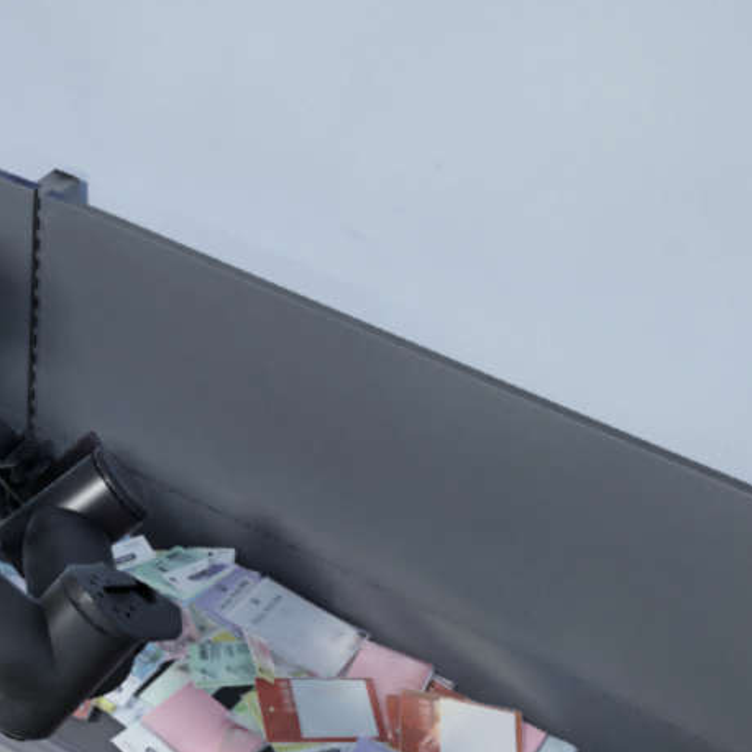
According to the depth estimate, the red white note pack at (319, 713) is 1.79 metres from the camera.
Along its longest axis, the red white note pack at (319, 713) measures 0.13 metres.
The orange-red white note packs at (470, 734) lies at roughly 1.80 metres from the camera.
